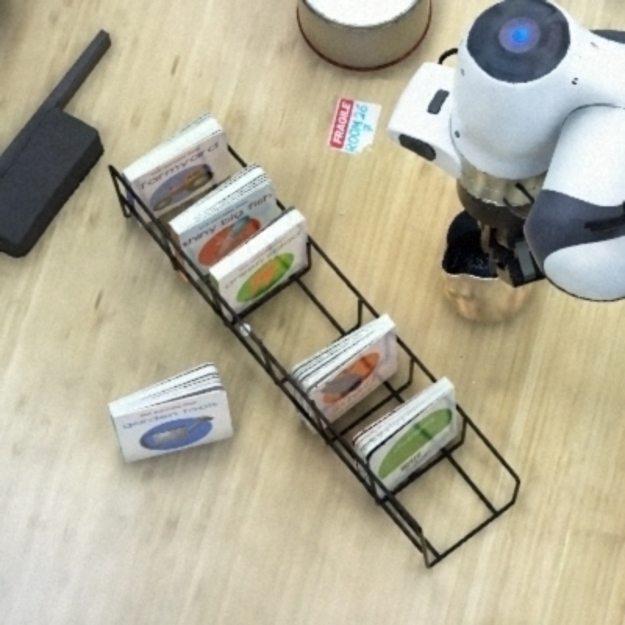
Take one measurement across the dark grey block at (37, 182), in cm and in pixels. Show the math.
Real span ≈ 5.7 cm
Opposite edges: (11, 164), (67, 203)
Span in pixels = √((67 − 11)² + (203 − 164)²) = 68 px
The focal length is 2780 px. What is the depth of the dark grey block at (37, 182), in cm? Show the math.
Distance = focal length × real span ÷ span in pixels = 2780 × 5.7 ÷ 68 = 233.0 cm
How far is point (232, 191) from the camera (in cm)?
223.7
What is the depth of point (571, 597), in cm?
222.1
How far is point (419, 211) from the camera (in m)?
2.347
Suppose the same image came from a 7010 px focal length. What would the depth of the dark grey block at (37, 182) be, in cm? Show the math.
Distance = focal length × real span ÷ span in pixels = 7010 × 5.7 ÷ 68 = 587.6 cm
